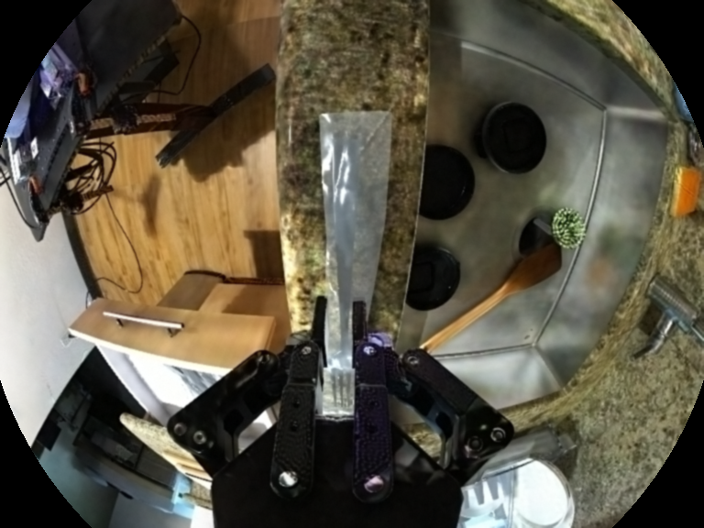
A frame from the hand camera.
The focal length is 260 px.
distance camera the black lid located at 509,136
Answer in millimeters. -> 262 mm
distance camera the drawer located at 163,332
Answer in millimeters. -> 334 mm
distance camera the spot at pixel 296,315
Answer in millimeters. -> 198 mm
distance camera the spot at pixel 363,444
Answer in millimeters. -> 65 mm
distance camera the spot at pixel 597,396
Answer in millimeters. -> 325 mm
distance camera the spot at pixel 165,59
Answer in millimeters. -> 524 mm
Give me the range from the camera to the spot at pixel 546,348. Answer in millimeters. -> 420 mm
